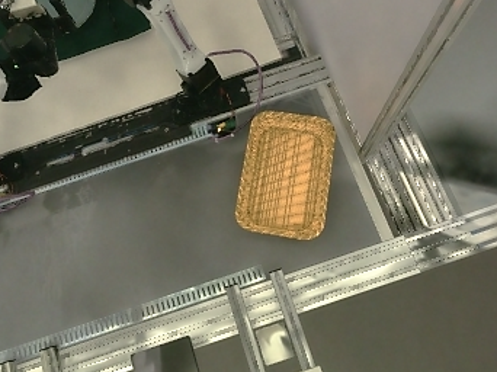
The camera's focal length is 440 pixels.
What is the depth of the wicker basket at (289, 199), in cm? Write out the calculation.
Actual size ≈ 29.5 cm
Edge pixels: (277, 235), (297, 115)
Size in the image = √((297 - 277)² + (235 - 115)²) = 122 px
Depth = focal length · actual size / size in the image = 440 · 29.5 / 122 = 106.4 cm
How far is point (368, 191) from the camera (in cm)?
105.0
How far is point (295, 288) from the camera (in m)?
1.003
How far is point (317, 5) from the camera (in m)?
1.067
